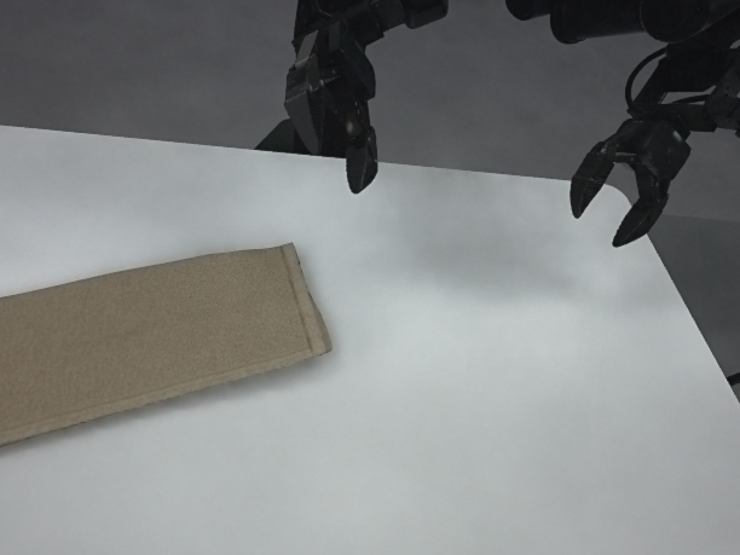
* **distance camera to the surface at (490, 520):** 44.8cm
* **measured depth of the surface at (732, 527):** 49.4cm
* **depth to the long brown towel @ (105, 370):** 44.1cm
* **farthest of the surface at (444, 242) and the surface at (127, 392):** the surface at (444, 242)
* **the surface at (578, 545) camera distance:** 45.1cm
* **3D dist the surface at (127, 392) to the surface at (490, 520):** 39.9cm
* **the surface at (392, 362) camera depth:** 52.6cm
